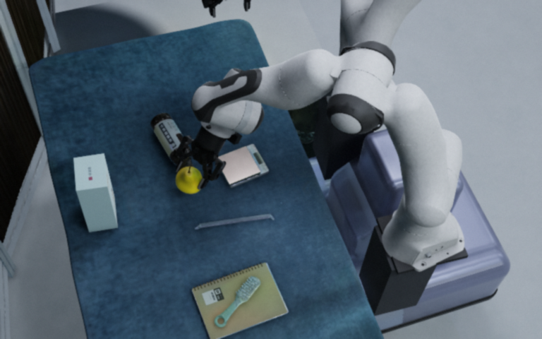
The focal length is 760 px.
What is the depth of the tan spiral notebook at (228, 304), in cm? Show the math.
Actual span ≈ 21.1 cm
Opposite edges: (201, 315), (277, 286)
Span in the image = √((277 - 201)² + (315 - 286)²) = 81 px
Distance = focal length · actual span / span in the image = 760 · 21.1 / 81 = 198.0 cm
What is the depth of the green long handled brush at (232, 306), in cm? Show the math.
Actual span ≈ 16.7 cm
Opposite edges: (216, 326), (257, 277)
Span in the image = √((257 - 216)² + (326 - 277)²) = 64 px
Distance = focal length · actual span / span in the image = 760 · 16.7 / 64 = 198.3 cm
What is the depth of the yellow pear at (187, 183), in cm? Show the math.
Actual span ≈ 7.4 cm
Opposite edges: (185, 193), (191, 166)
Span in the image = √((191 - 185)² + (193 - 166)²) = 28 px
Distance = focal length · actual span / span in the image = 760 · 7.4 / 28 = 200.9 cm
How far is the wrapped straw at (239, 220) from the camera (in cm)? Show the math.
Actual span ≈ 20.7 cm
Opposite edges: (198, 225), (273, 216)
Span in the image = √((273 - 198)² + (225 - 216)²) = 76 px
Distance = focal length · actual span / span in the image = 760 · 20.7 / 76 = 207.0 cm
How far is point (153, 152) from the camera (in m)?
2.220
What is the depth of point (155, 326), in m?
1.939
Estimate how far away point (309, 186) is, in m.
2.174
